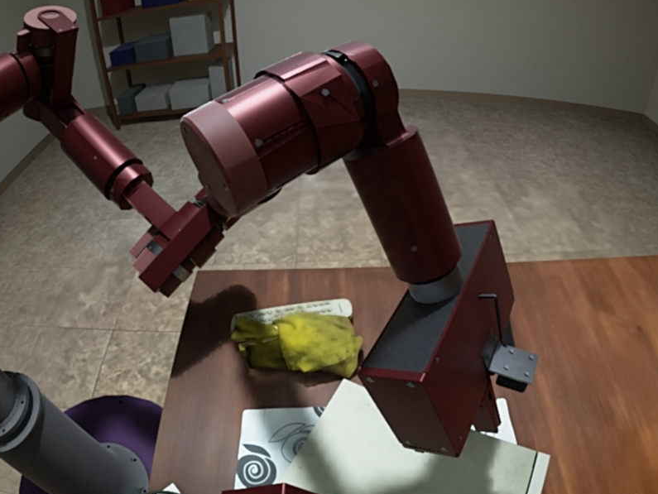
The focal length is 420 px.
The distance from the camera to the white remote control located at x=271, y=315 is 578 mm.
The yellow cloth located at x=271, y=350 sits 526 mm from the camera.
The scene depth at pixel x=69, y=93 is 527 mm.
Measured from the camera, pixel x=377, y=52 is 194 mm away.
